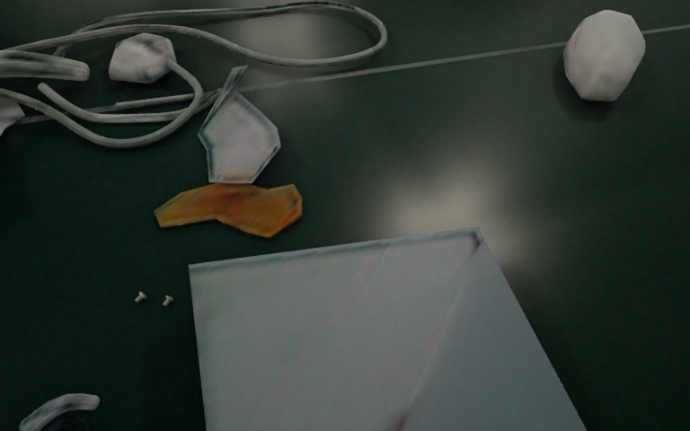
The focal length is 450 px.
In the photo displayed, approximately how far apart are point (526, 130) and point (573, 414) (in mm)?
236

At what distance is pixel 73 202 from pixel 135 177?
0.04 m

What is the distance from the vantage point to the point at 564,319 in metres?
0.27

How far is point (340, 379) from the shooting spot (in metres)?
0.18

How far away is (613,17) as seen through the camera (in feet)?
1.35

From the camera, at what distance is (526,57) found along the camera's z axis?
0.43 m

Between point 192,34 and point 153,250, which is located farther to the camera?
point 192,34

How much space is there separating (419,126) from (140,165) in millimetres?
198

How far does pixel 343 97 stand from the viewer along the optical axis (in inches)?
13.80

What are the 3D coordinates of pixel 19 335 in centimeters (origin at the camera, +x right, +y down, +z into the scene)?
(-15.1, 5.6, 21.0)

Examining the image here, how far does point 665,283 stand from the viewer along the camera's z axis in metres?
0.29

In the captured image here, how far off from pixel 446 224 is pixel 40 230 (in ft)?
0.77

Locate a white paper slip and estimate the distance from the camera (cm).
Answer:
(228, 153), 28.9 cm

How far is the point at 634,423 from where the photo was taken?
23.4 centimetres

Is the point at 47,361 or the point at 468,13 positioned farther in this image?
the point at 468,13

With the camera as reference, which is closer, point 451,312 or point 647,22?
point 451,312

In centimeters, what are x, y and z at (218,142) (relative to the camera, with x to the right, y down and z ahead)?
(-8.3, -4.8, 29.9)

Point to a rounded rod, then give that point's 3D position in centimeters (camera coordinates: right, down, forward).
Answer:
(22,66), at (-19.8, -9.1, 27.8)

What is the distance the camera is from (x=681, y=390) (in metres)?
0.25
